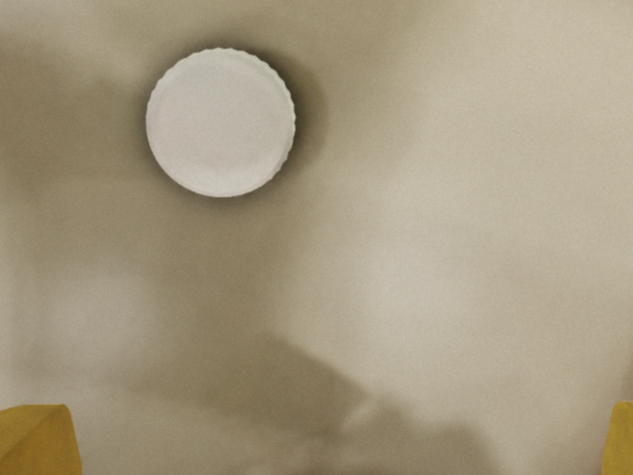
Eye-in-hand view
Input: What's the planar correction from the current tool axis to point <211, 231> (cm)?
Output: left 3.3 centimetres, then down 3.2 centimetres
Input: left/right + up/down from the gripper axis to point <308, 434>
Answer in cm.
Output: left 0.7 centimetres, then down 9.3 centimetres
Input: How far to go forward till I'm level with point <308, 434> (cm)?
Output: 9.3 centimetres
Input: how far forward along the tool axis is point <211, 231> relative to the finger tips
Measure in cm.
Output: 10.5 centimetres
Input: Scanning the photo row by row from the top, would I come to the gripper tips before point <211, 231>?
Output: no
